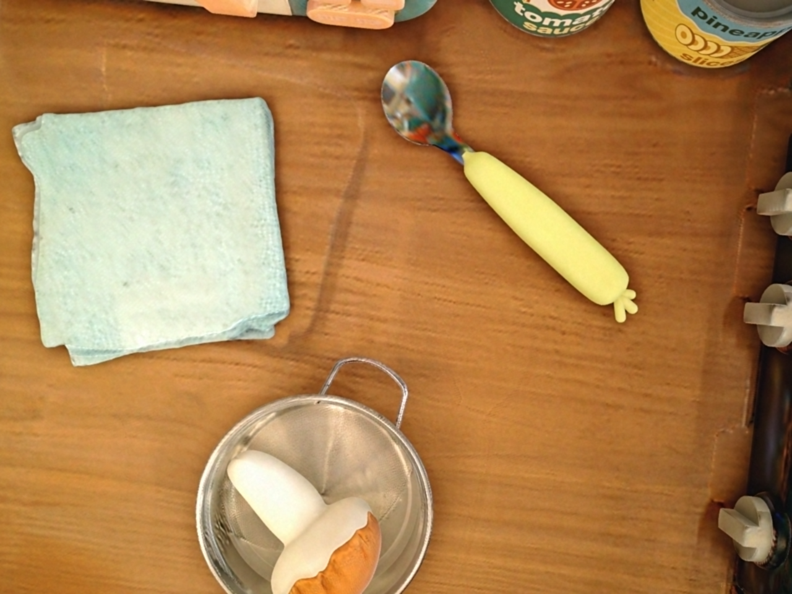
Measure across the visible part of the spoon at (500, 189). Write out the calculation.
Real span ≈ 15.1 cm
Opposite edges: (388, 72), (624, 319)
Apparent span = sqrt((624 - 388)^2 + (319 - 72)^2) = 342 px
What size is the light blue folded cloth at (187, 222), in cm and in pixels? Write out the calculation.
Real span ≈ 11.0 cm
Opposite edges: (32, 243), (276, 211)
Apparent span = sqrt((276 - 32)^2 + (243 - 211)^2) = 246 px
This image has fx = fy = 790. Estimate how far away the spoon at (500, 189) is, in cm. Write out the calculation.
Depth = focal length * real span / apparent span = 790 * 15.1 / 342 = 34.9 cm
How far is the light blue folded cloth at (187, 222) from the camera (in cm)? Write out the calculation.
Depth = focal length * real span / apparent span = 790 * 11.0 / 246 = 35.3 cm
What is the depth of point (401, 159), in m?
0.36
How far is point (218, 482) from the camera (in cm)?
34.4
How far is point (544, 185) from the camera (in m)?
0.36
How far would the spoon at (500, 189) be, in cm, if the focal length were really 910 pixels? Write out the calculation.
Depth = focal length * real span / apparent span = 910 * 15.1 / 342 = 40.2 cm
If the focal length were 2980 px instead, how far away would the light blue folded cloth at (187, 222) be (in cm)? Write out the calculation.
Depth = focal length * real span / apparent span = 2980 * 11.0 / 246 = 133.3 cm
